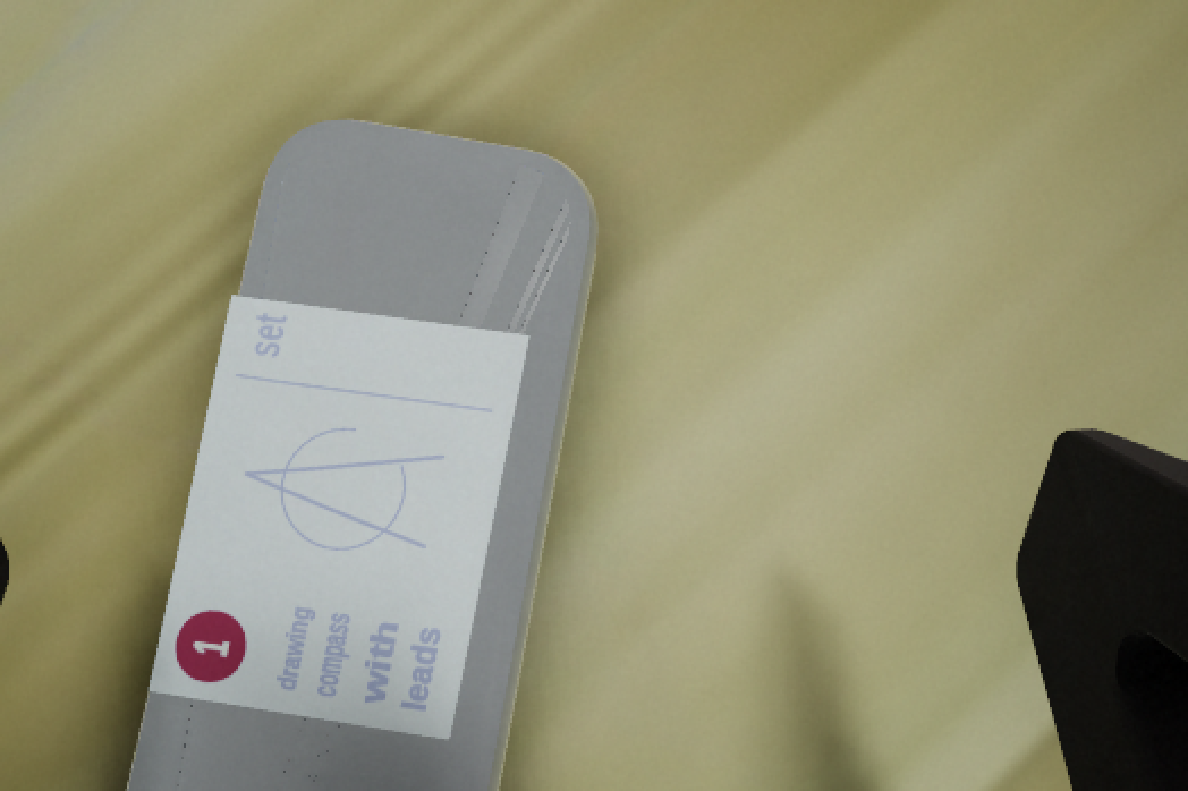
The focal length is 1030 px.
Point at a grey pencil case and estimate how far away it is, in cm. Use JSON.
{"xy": [388, 622], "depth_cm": 12.1}
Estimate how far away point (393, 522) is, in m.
0.123
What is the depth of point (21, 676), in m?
0.137
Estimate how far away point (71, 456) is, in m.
0.141
